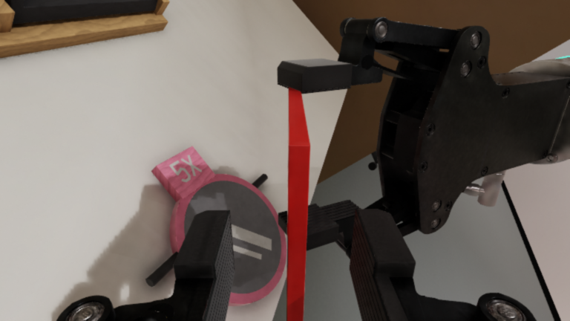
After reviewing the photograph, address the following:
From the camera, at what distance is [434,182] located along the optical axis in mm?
138

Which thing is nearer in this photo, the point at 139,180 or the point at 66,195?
the point at 66,195

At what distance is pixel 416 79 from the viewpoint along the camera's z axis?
14.3cm

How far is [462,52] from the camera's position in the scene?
4.60 inches

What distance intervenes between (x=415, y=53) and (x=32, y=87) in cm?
20.8

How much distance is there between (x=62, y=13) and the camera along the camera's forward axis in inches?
8.02

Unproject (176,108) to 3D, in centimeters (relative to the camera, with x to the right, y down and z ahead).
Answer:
(-8.7, -4.2, 25.7)

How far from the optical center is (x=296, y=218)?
6.3cm

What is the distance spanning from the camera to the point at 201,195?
0.222 metres

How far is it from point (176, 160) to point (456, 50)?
17.8cm

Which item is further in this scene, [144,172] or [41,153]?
[144,172]

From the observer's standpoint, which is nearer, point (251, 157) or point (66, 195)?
point (66, 195)

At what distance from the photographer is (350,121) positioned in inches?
34.25

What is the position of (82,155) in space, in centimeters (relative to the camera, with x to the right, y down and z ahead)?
(-11.9, -0.3, 18.9)

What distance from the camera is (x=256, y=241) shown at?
235mm

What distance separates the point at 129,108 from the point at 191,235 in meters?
0.192
